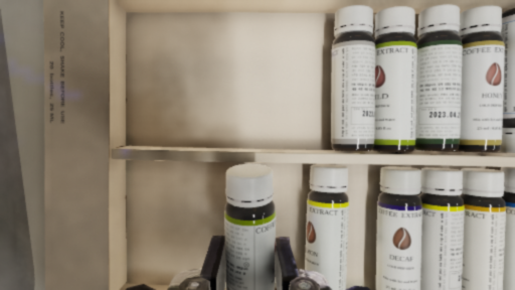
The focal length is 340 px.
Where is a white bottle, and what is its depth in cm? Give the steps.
Pixel: (242, 235)
Edges: (225, 245), (275, 245)
Span in pixels = 275 − 225 = 50 px
Real span ≈ 2.3 cm
Distance = focal length × real span / span in pixels = 340 × 2.3 / 50 = 15.6 cm
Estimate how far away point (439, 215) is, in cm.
18.5
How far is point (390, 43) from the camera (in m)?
0.182
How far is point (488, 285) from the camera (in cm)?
18.4
